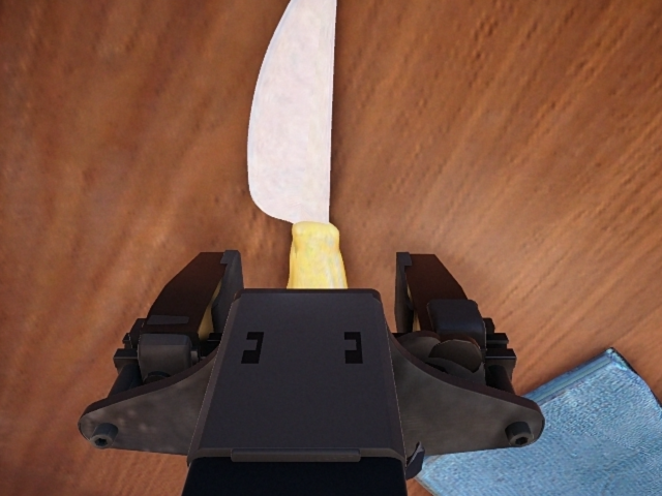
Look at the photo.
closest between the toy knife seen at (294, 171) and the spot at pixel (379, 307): spot at pixel (379, 307)
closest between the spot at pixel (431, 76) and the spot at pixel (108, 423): spot at pixel (108, 423)
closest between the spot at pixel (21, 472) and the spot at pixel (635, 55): spot at pixel (635, 55)
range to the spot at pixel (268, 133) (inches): 6.0
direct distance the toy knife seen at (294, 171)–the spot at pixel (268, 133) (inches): 0.5
